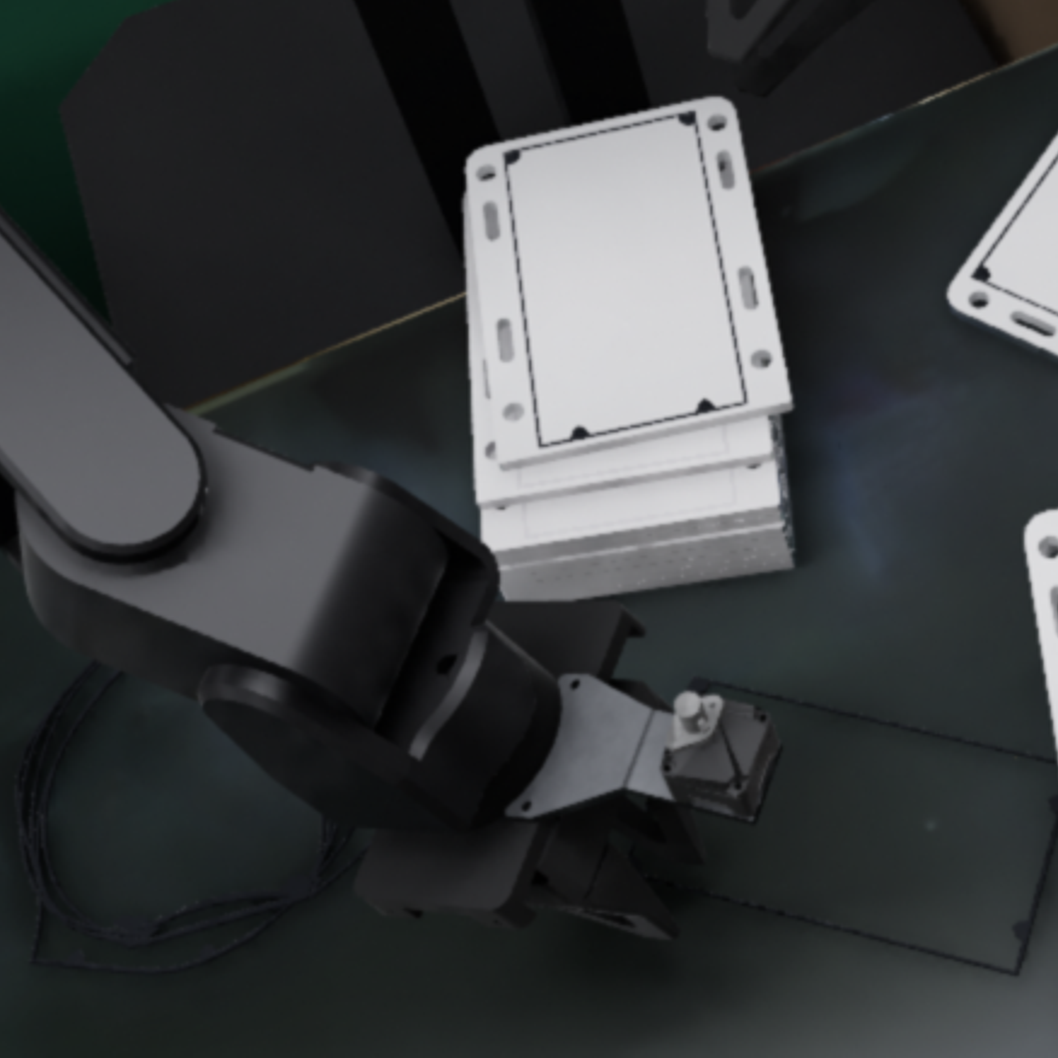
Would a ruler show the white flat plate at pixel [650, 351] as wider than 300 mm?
no
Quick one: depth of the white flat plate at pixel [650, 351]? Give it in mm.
881
